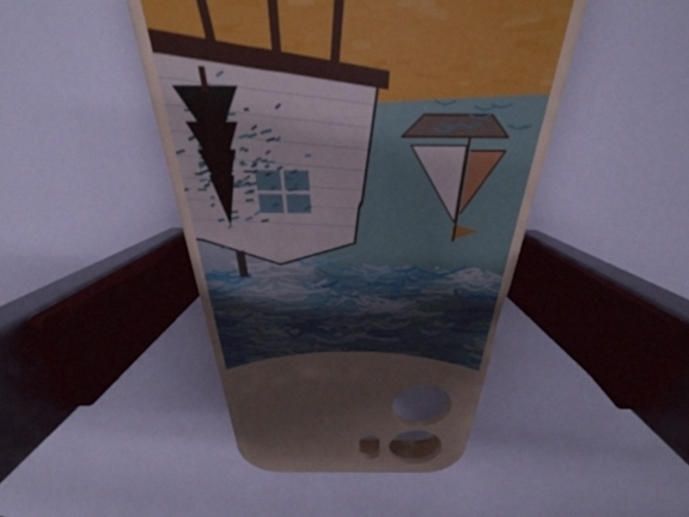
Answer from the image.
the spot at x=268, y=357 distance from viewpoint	7.6 centimetres
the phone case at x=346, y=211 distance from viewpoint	6.0 centimetres
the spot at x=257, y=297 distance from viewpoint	6.9 centimetres
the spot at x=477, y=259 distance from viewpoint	6.3 centimetres
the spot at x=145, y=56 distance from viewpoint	5.0 centimetres
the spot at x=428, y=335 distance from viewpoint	7.2 centimetres
